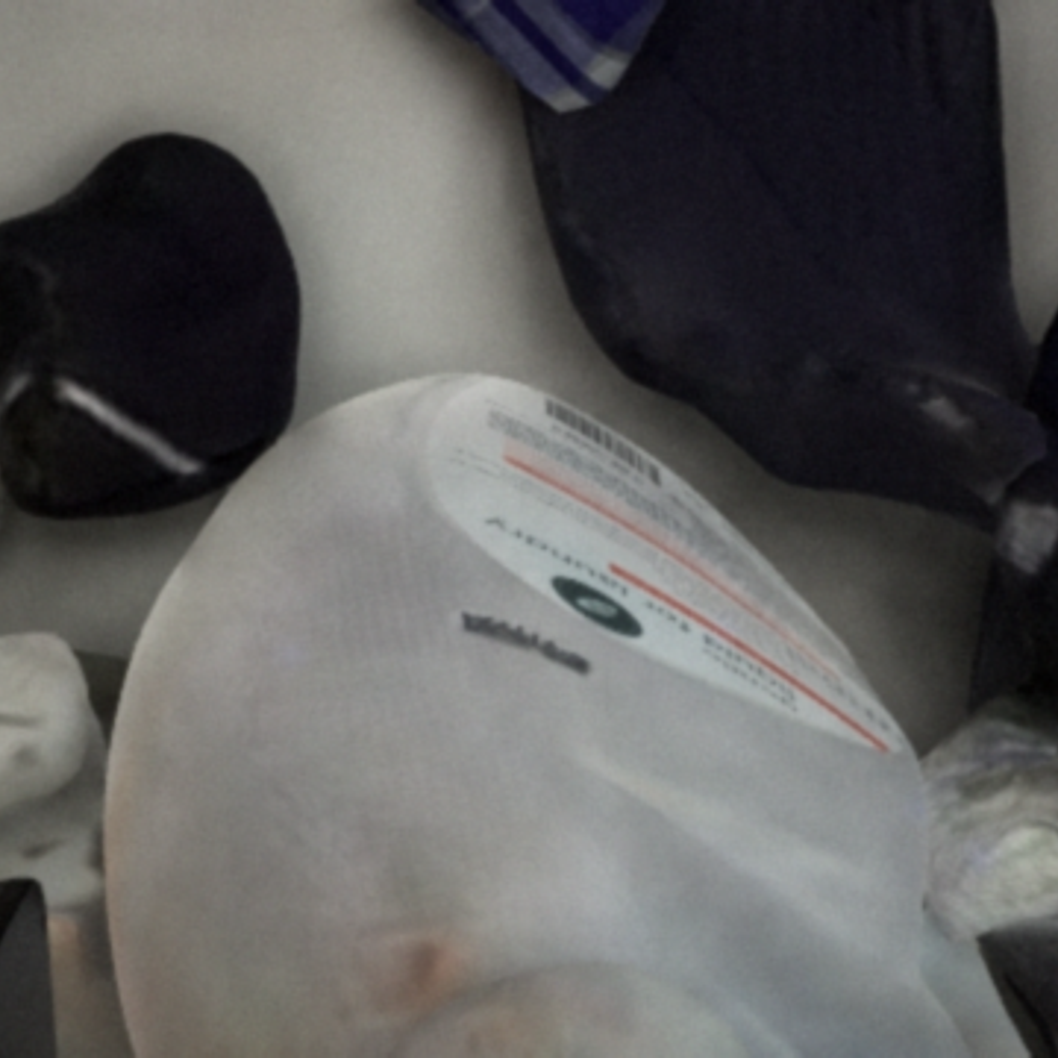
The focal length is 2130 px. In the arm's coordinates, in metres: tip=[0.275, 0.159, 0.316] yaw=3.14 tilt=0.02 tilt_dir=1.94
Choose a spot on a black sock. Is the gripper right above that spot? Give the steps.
Black sock: at (113, 310)
Where the gripper would land: (535, 315)
Gap right in the picture ≈ -0.089 m
Gap up in the picture ≈ 0.007 m
Picture right, in the arm's axes = (cos(yaw), sin(yaw)) = (cos(3.14), sin(3.14)) = (-1.000, 0.002)
Picture up, in the arm's axes = (-sin(yaw), cos(yaw)) = (-0.002, -1.000)
Move = gap right × picture right + gap up × picture up = -0.089 × (-1.000, 0.002) + 0.007 × (-0.002, -1.000) = (0.089, -0.007) m
Goal = tip + move = (0.275, 0.159) + (0.089, -0.007) = (0.364, 0.152) m
Length of the move = √(0.089² + (-0.007)²) = 0.089 m
Lined up (within 0.02 m)? 0.089 ≥ 0.02, so no
